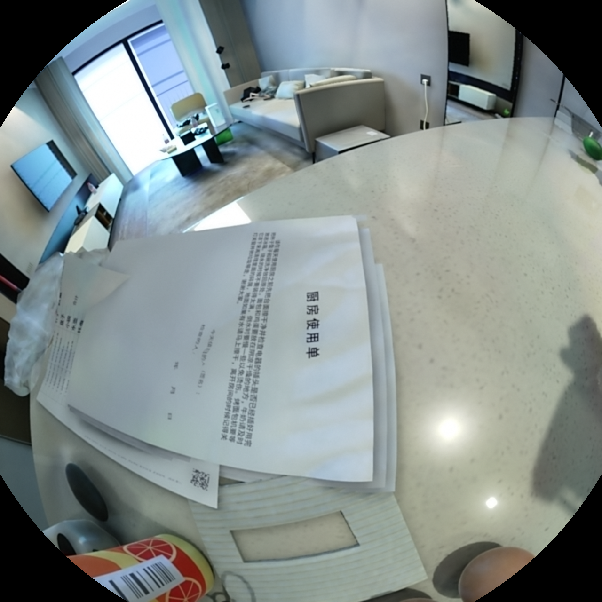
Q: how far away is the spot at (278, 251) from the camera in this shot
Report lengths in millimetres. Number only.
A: 191
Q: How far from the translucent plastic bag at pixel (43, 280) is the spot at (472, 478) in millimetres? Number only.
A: 515
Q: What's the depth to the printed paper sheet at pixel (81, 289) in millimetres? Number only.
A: 180
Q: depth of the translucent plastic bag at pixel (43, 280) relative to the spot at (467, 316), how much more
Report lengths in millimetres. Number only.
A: 71
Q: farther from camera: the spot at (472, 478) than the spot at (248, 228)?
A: no
